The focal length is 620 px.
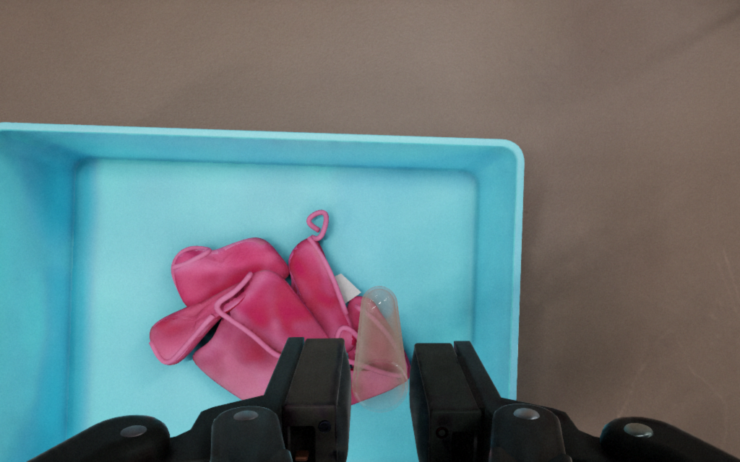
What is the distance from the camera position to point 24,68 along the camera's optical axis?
45.8cm

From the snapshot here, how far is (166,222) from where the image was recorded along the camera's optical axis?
0.455 m

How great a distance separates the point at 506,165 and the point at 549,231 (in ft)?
0.317

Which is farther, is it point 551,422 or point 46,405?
point 46,405

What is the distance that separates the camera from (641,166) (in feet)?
1.504

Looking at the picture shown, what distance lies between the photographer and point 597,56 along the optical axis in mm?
458

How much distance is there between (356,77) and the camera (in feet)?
1.503

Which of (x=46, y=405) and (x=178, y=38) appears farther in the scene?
(x=178, y=38)

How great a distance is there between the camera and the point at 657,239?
45.8 centimetres

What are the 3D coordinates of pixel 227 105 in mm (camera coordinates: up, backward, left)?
(94, -458, 106)

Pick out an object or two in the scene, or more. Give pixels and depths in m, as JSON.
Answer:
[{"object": "glass test tube", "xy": [381, 384], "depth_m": 0.182}]

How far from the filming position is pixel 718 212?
45.8 cm

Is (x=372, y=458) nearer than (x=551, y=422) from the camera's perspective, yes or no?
No

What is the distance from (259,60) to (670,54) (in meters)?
0.305

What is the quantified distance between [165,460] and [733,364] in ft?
1.548

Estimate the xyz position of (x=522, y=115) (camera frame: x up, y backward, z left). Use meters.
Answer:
(0.086, -0.458, -0.113)

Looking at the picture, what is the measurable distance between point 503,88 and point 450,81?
1.56 inches

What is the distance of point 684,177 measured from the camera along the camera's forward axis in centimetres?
45.8
